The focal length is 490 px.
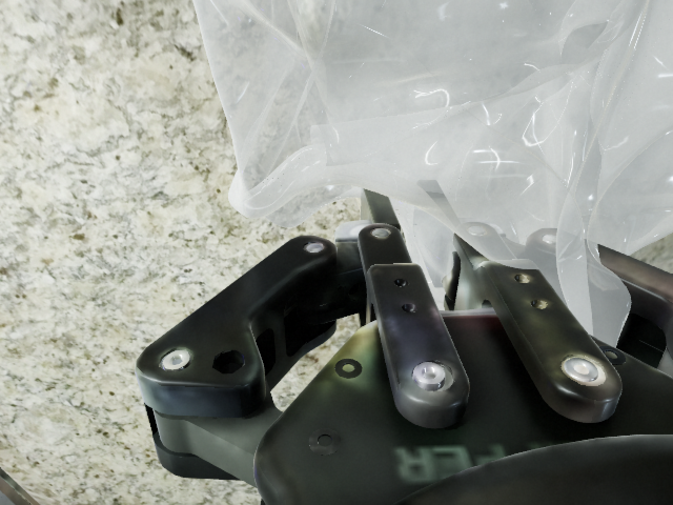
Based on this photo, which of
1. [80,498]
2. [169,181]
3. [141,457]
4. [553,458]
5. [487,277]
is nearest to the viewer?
[553,458]

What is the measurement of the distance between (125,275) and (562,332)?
385 mm

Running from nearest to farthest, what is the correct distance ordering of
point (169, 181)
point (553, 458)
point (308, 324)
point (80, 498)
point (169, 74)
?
point (553, 458)
point (308, 324)
point (169, 74)
point (169, 181)
point (80, 498)

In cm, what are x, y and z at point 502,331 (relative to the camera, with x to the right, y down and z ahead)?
(3.4, 1.6, 10.0)

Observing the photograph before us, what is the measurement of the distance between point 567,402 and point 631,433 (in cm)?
1.1

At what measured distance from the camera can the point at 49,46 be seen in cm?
31.9

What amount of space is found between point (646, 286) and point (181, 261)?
352 mm

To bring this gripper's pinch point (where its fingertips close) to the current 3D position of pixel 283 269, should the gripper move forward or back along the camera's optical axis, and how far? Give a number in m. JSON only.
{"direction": "back", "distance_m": 0.061}

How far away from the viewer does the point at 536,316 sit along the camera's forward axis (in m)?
0.09

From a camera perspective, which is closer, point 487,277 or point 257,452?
point 257,452

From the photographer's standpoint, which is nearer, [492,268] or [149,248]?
[492,268]

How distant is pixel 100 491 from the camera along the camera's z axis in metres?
0.55

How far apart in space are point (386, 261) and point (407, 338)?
0.107ft

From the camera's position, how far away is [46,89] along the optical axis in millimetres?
332

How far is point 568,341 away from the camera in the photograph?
0.09 m

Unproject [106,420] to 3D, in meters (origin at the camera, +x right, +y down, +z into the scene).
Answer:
(-0.232, 0.169, 0.493)

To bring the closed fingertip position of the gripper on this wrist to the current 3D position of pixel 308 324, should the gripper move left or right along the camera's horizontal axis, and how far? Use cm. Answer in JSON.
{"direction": "left", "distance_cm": 2.9}

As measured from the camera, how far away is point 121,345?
445 millimetres

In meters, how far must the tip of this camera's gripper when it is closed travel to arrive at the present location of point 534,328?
0.09

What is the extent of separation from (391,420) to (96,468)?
1.848 feet

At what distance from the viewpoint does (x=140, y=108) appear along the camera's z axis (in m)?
0.34

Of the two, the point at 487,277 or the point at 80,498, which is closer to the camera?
the point at 487,277

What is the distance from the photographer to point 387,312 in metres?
0.09

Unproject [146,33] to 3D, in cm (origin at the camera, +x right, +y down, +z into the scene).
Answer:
(-12.2, -14.1, 31.5)

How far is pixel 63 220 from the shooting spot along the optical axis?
38.1 cm

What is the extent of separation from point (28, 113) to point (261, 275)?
1.039 feet

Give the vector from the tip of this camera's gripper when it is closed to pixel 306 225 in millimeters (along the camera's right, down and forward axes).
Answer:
(-45, -5, 210)
